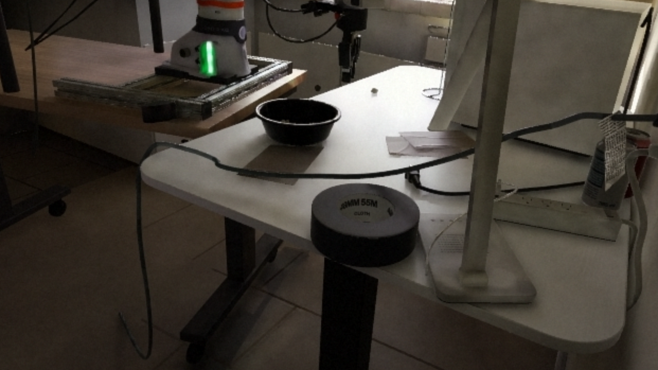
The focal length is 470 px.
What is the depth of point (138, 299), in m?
1.564
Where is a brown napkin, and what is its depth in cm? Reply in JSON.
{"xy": [398, 146], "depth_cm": 99.5}
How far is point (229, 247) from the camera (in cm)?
144.8
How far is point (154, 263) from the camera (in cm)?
174.3
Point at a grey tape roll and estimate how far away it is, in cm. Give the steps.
Pixel: (340, 224)
Edge pixels: (310, 225), (418, 225)
Apparent size = 418 - 310 = 108 px
Actual size ~ 14.4 cm
Distance from the camera = focal length * actual size / apparent size = 470 * 14.4 / 108 = 62.7 cm
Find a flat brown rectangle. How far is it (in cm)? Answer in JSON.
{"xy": [452, 136], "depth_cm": 108.5}
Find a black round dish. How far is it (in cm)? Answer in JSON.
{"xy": [300, 116], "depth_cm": 106.9}
